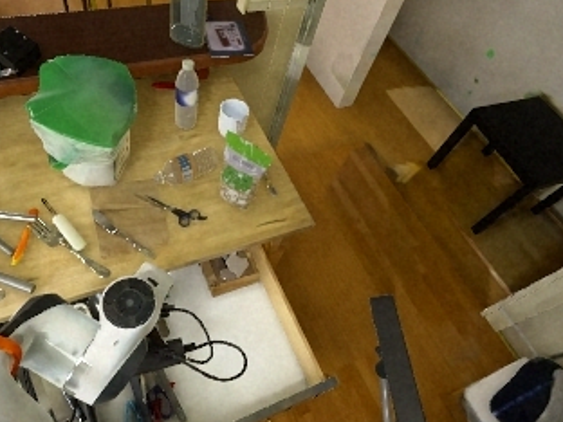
Can you estimate how long the white bucket is? Answer in mm. Answer in JSON. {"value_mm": 310}
Find the depth of the white bucket. Answer in mm. Answer in JSON. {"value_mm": 860}
